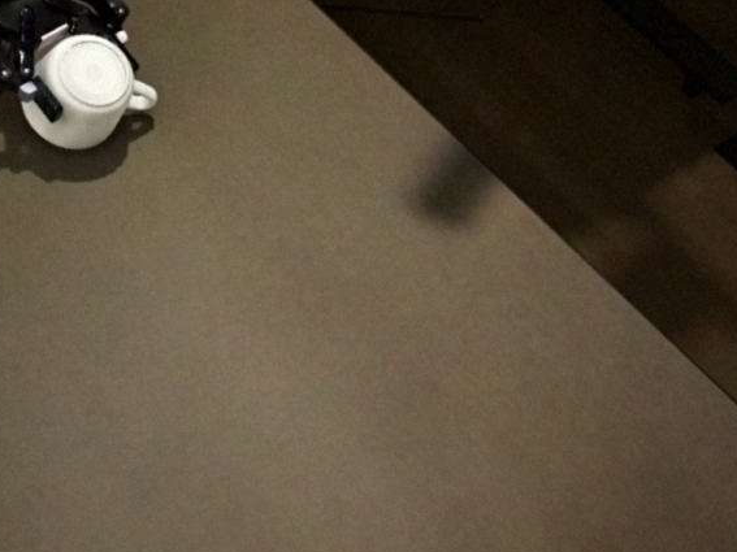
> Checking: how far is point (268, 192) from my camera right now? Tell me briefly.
4.6 feet.
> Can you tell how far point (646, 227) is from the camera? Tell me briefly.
Somewhere near 8.8 feet.
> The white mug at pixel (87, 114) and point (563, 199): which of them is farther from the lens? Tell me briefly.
Point (563, 199) is the farther one.
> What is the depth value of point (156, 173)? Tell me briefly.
I'd say 4.6 feet.
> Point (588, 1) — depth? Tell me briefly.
I'd say 10.0 feet.
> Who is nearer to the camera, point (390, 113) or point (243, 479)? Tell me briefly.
The closer one is point (243, 479).
